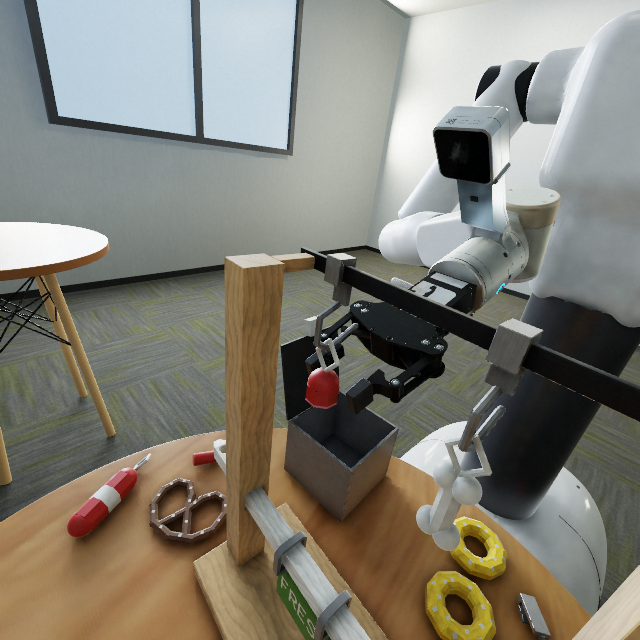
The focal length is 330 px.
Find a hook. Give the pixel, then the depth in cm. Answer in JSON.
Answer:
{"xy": [514, 338], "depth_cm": 12.3}

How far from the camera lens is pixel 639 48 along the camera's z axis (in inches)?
15.70

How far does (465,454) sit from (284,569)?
2.242ft

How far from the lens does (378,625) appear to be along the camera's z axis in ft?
0.886

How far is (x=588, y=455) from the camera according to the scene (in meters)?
1.575

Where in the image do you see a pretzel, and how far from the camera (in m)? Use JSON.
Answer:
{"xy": [163, 528], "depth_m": 0.311}

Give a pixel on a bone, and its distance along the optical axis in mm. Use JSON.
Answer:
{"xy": [446, 535], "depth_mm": 169}

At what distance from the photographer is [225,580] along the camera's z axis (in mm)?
275

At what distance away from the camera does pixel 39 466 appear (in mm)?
1200

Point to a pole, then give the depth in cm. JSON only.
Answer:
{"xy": [313, 591], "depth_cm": 20.1}

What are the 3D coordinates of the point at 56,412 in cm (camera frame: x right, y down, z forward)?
(-113.7, 39.9, 143.6)

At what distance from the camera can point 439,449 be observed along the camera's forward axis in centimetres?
87.9

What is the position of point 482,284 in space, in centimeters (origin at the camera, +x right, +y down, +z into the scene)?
(13.6, -3.0, 27.9)

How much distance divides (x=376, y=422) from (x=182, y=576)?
234 mm

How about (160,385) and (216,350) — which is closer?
(160,385)

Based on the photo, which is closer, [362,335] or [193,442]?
[362,335]

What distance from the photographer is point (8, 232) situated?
1.112 m

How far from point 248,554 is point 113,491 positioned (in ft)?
0.488

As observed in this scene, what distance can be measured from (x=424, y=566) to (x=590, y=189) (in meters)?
0.522

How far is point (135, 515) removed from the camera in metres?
0.327

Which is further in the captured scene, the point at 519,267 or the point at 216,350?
the point at 216,350
